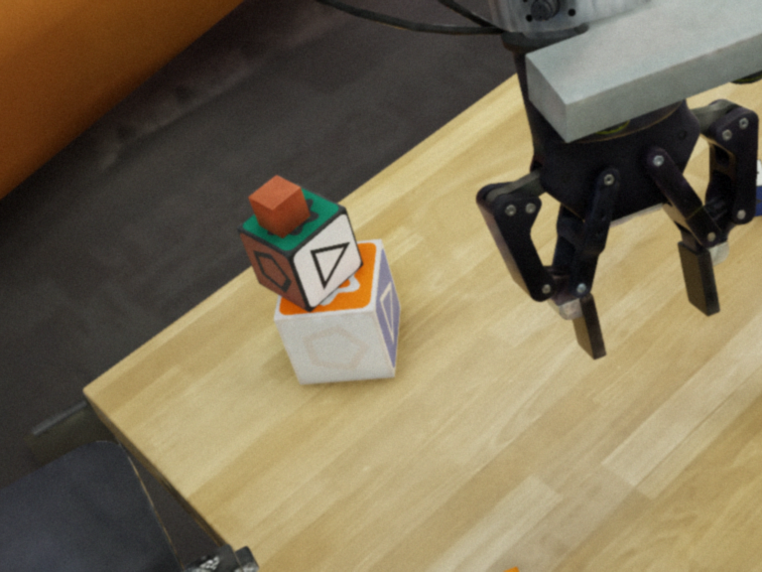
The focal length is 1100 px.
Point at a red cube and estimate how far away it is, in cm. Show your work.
Pixel: (282, 207)
Opposite edges: (263, 184), (296, 227)
Size in the image = √((296 − 263)² + (227 − 184)²) = 54 px
True size ≈ 3.5 cm
Distance = focal length × true size ÷ size in the image = 1100 × 3.5 ÷ 54 = 71.3 cm
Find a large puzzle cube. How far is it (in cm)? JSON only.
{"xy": [325, 333], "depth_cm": 74.4}
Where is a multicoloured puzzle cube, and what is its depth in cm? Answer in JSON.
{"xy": [304, 276], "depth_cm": 71.5}
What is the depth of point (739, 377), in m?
0.71
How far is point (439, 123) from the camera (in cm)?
221.0
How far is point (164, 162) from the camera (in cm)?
233.2
